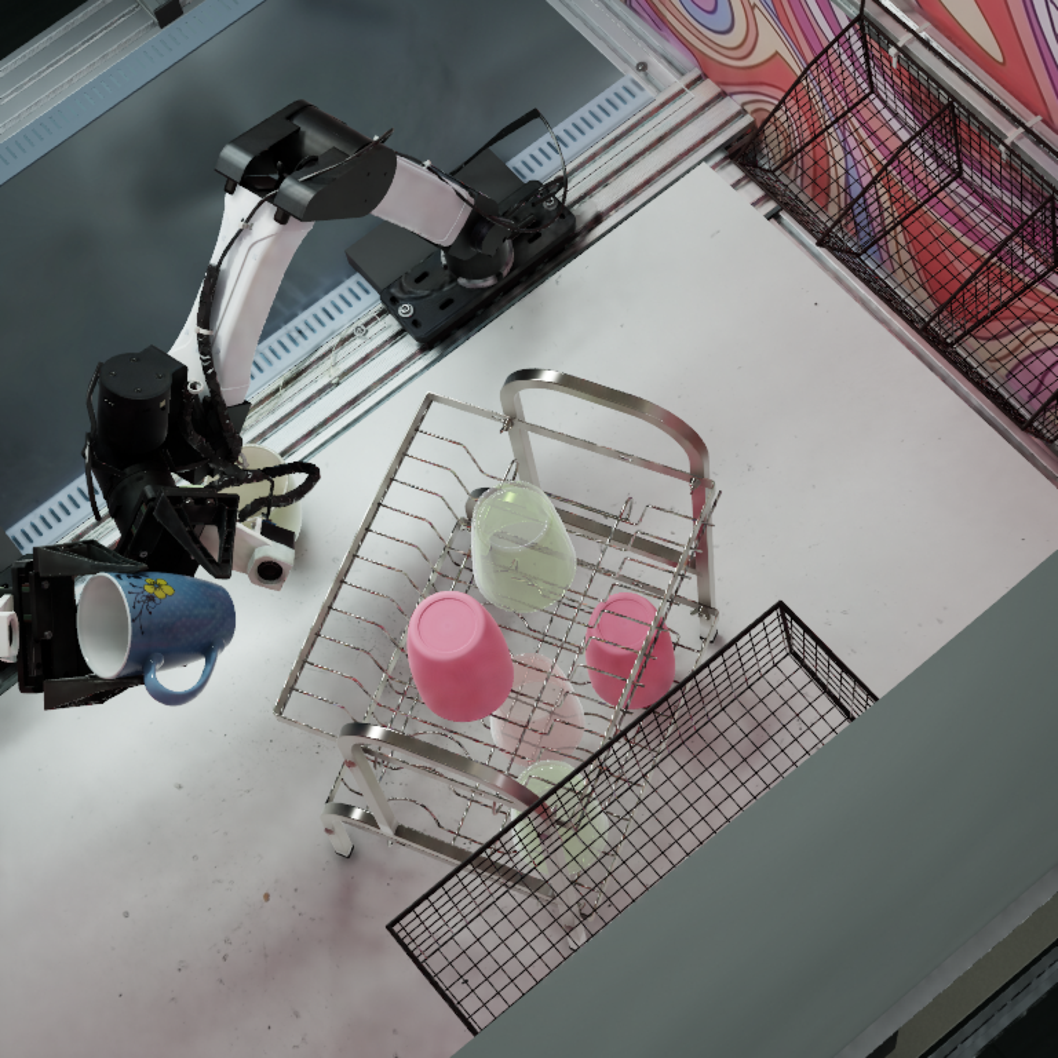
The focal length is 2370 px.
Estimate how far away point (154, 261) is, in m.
2.376
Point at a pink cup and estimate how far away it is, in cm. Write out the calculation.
Location: (464, 642)
Endpoints: (410, 672), (505, 640)
Size in the image = sqrt((505 - 410)**2 + (672 - 640)**2) = 100 px
True size ~ 7.5 cm
Depth = focal length * true size / size in the image = 2370 * 7.5 / 100 = 177.8 cm
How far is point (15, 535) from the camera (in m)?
2.257
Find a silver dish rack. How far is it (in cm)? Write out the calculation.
Location: (586, 528)
Endpoints: (345, 556), (633, 696)
Size in the image = sqrt((633 - 345)**2 + (696 - 556)**2) = 320 px
True size ~ 25.9 cm
Depth = focal length * true size / size in the image = 2370 * 25.9 / 320 = 191.8 cm
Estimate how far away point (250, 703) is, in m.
2.157
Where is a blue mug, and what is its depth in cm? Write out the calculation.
Location: (150, 610)
Endpoints: (80, 597), (217, 655)
Size in the image = sqrt((217 - 80)**2 + (655 - 597)**2) = 149 px
True size ~ 11.5 cm
Depth = focal length * true size / size in the image = 2370 * 11.5 / 149 = 182.9 cm
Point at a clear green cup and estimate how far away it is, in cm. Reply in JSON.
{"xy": [531, 568], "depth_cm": 180.8}
